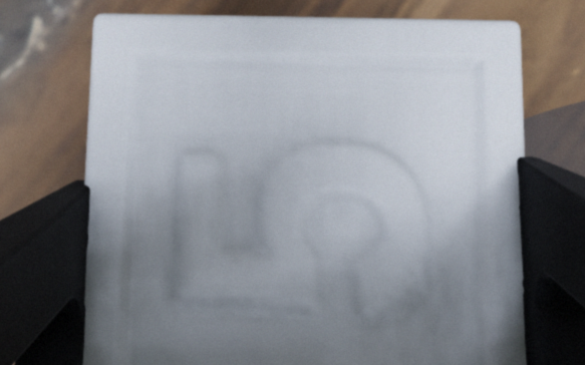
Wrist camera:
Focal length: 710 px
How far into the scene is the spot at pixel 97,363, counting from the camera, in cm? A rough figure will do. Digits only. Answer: 8
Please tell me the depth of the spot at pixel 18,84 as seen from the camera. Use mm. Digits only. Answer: 178
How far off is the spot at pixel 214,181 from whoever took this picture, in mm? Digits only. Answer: 81
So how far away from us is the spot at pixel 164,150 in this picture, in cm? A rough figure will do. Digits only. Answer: 8
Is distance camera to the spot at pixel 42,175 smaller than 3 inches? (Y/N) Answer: N
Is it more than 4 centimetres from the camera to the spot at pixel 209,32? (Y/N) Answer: Y
